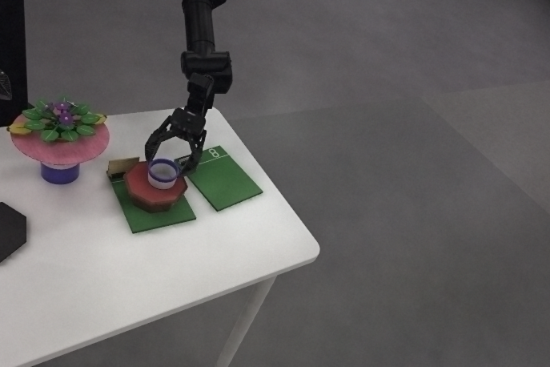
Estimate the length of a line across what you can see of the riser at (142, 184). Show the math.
Physical size ≈ 13.5 cm
Opposite edges: (123, 176), (178, 200)
Size in the image = √((178 - 123)² + (200 - 176)²) = 60 px
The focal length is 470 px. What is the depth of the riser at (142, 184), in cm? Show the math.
Distance = focal length × physical size / size in the image = 470 × 13.5 / 60 = 105.8 cm
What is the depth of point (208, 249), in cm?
104.2
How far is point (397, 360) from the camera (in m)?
1.923
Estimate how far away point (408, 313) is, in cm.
211.6
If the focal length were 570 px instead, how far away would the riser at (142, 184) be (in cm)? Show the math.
Distance = focal length × physical size / size in the image = 570 × 13.5 / 60 = 128.2 cm
